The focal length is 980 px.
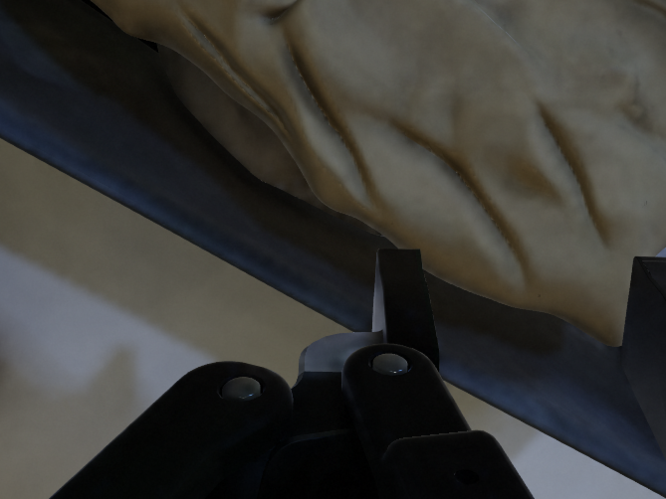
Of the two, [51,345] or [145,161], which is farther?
[51,345]

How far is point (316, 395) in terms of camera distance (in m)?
0.127

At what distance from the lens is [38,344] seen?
1.396 feet

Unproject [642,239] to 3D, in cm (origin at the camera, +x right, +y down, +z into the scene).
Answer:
(8.2, -0.3, 25.6)

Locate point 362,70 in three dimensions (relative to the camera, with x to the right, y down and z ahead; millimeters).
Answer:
(7, -43, 232)

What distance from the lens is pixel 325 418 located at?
12.2 cm

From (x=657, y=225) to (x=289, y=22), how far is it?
11.3 centimetres

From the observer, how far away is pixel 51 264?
1.348 ft

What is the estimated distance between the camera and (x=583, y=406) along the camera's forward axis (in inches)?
12.25

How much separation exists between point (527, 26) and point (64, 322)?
0.256 m

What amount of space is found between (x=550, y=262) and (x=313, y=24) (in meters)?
0.084

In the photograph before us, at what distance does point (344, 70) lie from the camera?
230 mm

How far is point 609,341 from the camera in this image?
279 mm

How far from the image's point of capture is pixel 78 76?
1.004 ft

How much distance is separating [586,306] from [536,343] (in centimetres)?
8.2

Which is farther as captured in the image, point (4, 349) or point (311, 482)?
point (4, 349)

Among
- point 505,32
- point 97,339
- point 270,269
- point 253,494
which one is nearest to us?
point 253,494

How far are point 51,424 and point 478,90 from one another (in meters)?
0.284

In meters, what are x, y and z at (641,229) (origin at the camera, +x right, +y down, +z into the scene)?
(0.081, -0.005, 0.253)

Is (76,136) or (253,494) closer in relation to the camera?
(253,494)

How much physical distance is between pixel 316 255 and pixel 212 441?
7.56 inches

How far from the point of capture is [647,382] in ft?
0.511

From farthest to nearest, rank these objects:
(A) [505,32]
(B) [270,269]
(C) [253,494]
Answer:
(B) [270,269], (A) [505,32], (C) [253,494]
